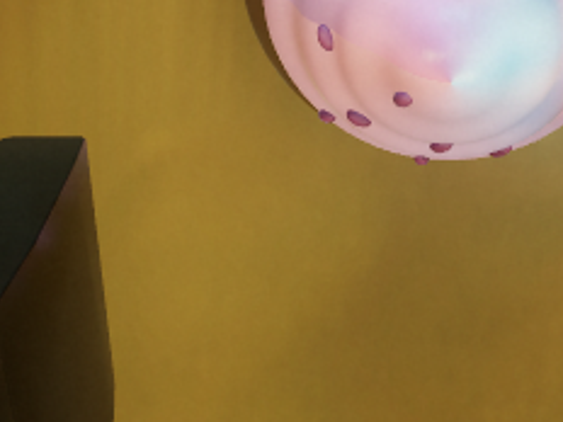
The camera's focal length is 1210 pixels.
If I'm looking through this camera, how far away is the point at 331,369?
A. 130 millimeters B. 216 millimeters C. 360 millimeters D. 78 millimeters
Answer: B.
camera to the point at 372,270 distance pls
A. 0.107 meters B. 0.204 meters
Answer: B.
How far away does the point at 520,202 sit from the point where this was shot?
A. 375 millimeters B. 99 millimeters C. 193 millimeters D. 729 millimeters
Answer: C.
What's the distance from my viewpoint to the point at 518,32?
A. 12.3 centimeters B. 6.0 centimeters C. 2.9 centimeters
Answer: A.
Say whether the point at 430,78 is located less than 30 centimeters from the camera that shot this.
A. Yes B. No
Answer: A.
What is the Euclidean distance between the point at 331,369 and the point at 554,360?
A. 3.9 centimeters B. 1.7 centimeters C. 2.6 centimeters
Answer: A.
